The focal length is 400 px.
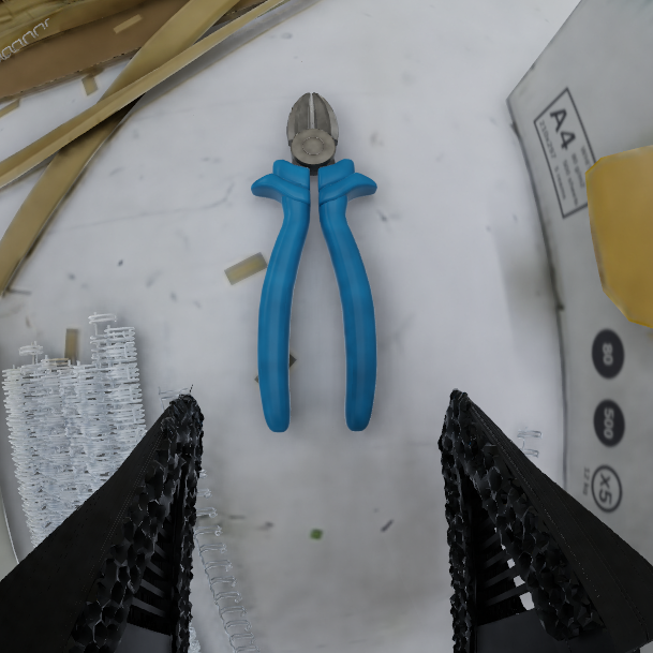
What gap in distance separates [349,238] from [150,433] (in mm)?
100

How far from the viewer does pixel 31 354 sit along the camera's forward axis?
0.147 metres

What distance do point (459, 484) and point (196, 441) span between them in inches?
2.75

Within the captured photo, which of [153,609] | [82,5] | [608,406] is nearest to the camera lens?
[153,609]

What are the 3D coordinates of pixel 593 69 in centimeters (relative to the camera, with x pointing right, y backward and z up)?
(10.2, -10.4, 9.7)

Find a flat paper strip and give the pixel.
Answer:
(16,239)

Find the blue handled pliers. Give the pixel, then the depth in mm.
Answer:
[315,143], 151 mm

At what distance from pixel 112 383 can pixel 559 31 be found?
0.776 ft

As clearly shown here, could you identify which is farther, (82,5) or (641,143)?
(82,5)

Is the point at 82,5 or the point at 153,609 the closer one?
the point at 153,609

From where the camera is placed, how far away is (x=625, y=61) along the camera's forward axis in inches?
3.44

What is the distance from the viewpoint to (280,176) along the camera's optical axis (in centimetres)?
14.8

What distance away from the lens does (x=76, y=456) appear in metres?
0.138

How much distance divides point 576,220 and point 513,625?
14.8 cm

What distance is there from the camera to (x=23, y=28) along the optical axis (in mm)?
147

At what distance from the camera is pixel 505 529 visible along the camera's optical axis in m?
0.068

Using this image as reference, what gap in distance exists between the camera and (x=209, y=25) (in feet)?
0.530

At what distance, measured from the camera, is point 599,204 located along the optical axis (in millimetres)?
88

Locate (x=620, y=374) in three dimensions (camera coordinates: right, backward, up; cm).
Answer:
(11.2, -12.1, -1.7)
